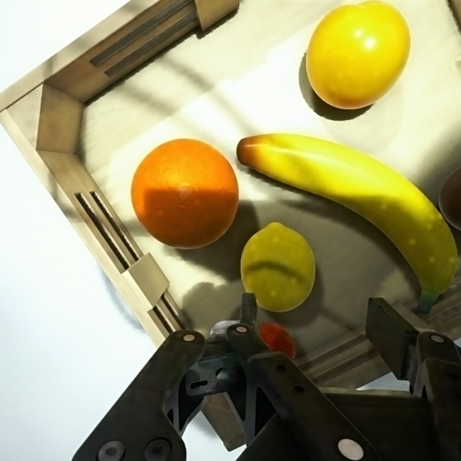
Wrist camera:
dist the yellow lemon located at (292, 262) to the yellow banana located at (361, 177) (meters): 0.071
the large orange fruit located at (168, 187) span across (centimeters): 6.7
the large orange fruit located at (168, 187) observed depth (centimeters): 17.0
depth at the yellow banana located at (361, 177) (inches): 7.8
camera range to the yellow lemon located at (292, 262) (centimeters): 19.4
